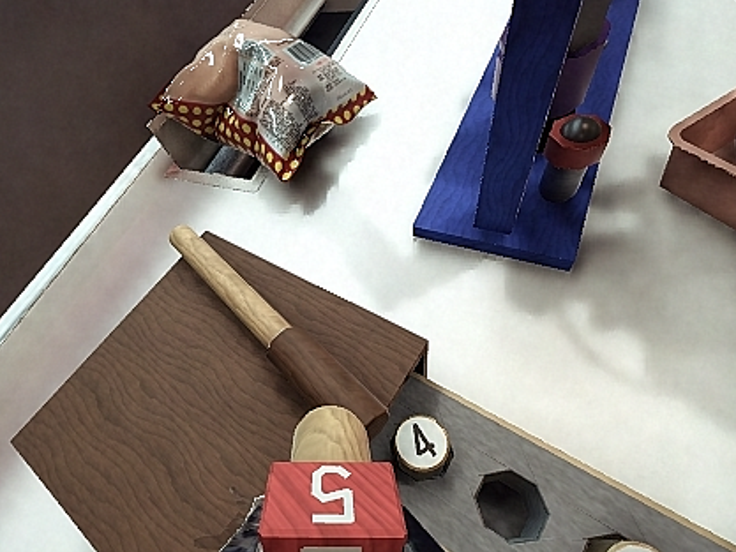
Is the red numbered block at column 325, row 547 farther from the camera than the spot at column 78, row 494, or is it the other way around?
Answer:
The spot at column 78, row 494
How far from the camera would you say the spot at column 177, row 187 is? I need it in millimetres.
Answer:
398 millimetres
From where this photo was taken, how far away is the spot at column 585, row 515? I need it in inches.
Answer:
6.8 inches
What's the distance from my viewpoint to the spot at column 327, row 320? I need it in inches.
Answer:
7.9 inches
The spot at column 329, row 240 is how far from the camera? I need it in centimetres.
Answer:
33.4 centimetres
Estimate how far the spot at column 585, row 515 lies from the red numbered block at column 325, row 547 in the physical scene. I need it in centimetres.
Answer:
14.8 centimetres
